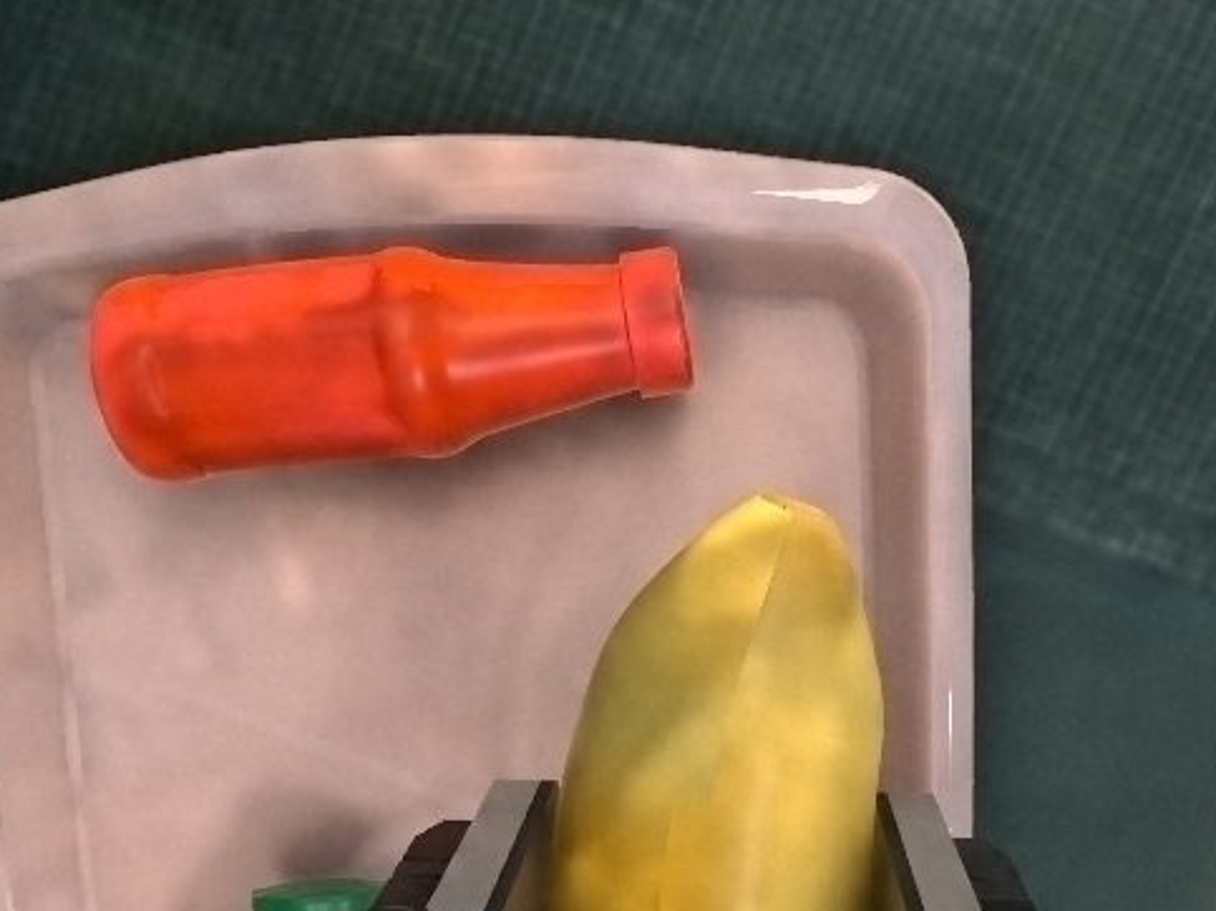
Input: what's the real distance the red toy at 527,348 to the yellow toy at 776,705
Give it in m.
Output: 0.072 meters
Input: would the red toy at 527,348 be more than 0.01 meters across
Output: yes
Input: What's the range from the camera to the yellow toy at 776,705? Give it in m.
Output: 0.134 meters
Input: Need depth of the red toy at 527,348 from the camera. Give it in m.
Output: 0.185 meters
